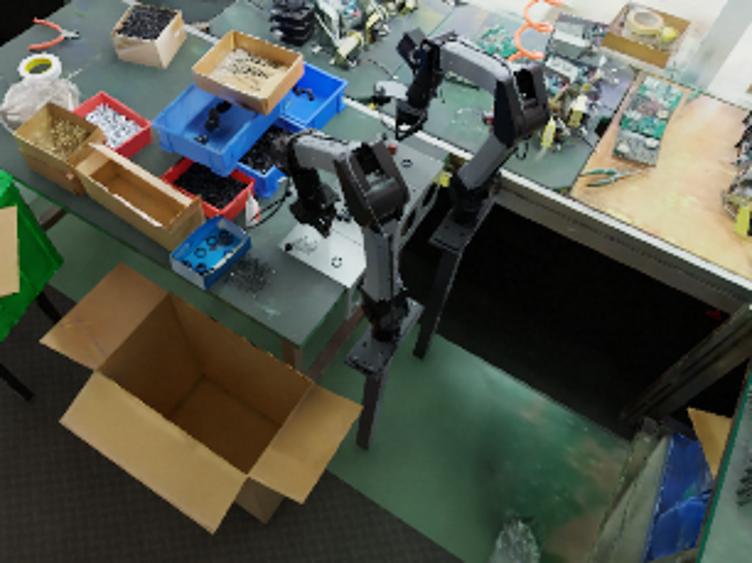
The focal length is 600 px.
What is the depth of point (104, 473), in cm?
187.4
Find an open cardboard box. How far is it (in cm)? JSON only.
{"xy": [163, 401], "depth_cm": 189.4}
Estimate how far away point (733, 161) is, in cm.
161.0
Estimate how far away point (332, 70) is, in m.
1.770
